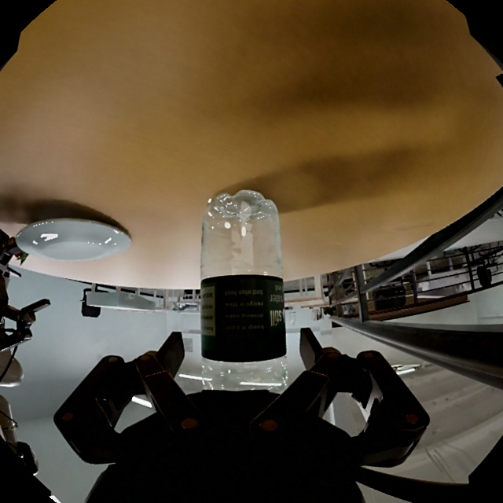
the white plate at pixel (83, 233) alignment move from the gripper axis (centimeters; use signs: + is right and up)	-16.2, 7.9
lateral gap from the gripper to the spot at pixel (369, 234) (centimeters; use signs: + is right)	16.3
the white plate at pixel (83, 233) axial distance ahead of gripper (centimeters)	2.8
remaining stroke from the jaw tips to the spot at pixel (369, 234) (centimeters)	10.7
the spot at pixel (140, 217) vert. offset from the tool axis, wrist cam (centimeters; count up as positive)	9.3
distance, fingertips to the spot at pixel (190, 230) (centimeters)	12.8
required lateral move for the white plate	left
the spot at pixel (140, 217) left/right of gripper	left
